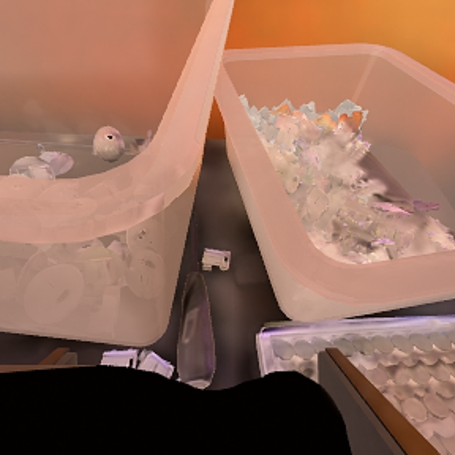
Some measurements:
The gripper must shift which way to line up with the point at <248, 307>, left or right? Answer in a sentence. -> The point at <248, 307> is positioned to the gripper's right.
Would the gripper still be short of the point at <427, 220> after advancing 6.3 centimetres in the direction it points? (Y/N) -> Y.
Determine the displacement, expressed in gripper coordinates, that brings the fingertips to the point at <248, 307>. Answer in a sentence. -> Measured from the fingertips in gripper coordinates, the point at <248, 307> lies 2.9 centimetres to the right, 1.3 centimetres down and 8.8 centimetres forward.
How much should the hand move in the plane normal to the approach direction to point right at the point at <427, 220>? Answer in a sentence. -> The in-plane displacement from the gripper axis to the point at <427, 220> amounts to 15.8 centimetres to the right and 4.4 centimetres up.
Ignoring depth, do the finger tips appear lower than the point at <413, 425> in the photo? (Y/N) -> N.
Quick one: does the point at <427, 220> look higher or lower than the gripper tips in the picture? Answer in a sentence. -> In the picture, the point at <427, 220> appears higher than the gripper tips.
